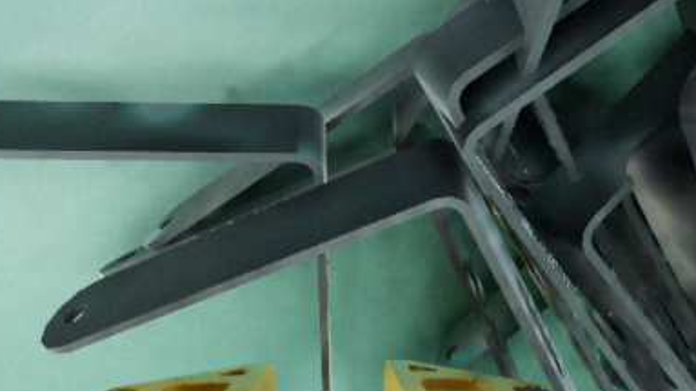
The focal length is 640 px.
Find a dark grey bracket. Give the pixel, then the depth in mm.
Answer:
(322, 220), 99 mm

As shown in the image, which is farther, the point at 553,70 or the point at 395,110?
the point at 395,110

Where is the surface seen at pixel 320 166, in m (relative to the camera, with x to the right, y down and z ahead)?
(-0.005, -0.005, 0.107)

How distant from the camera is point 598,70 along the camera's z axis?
14.2cm

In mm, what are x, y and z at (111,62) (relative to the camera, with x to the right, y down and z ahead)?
(-51, -28, 140)

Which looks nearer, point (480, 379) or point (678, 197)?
point (678, 197)

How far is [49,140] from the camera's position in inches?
4.22

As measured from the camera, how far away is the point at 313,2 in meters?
0.135

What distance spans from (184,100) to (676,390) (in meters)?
0.122

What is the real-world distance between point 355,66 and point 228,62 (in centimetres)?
2.7

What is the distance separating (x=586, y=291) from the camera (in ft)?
0.412

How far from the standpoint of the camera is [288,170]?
0.152m

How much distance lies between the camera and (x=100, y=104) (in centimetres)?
11.8

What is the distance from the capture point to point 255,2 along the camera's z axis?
0.443 ft

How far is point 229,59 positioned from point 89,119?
37mm

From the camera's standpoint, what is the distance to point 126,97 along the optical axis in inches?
5.66

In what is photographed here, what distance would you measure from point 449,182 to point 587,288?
47 mm

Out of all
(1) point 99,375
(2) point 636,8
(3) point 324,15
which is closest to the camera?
(2) point 636,8
